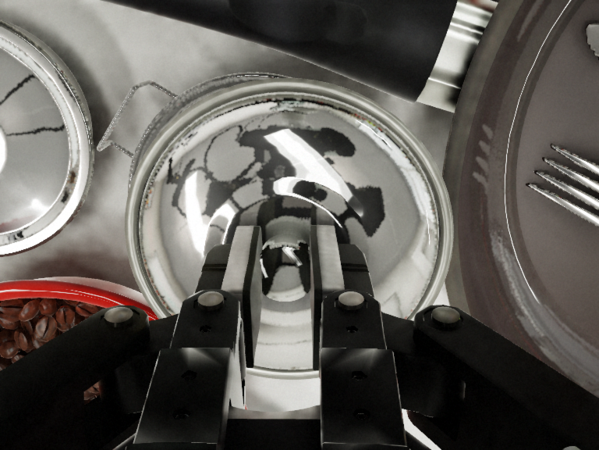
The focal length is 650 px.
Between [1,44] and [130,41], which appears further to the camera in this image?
[130,41]

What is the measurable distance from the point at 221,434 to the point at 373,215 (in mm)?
95

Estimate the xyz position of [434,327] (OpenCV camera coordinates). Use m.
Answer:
(0.026, 0.020, 0.128)

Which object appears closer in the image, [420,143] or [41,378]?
[41,378]

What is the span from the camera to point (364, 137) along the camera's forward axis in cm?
17.2

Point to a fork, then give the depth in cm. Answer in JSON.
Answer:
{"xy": [591, 217], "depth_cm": 27.5}

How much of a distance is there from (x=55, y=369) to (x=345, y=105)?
0.10 meters

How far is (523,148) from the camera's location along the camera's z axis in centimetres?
27.7

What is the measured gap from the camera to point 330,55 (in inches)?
7.93

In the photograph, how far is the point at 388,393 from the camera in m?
0.10

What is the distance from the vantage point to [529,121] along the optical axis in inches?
10.71

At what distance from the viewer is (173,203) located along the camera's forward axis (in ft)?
0.59

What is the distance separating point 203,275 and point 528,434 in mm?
81

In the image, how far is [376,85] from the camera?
22.0 centimetres

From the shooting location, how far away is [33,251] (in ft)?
0.98

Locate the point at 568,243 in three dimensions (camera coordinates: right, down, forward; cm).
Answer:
(12.2, 0.8, 29.4)

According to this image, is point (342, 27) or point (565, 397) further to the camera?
point (342, 27)

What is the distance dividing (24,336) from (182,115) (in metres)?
0.16
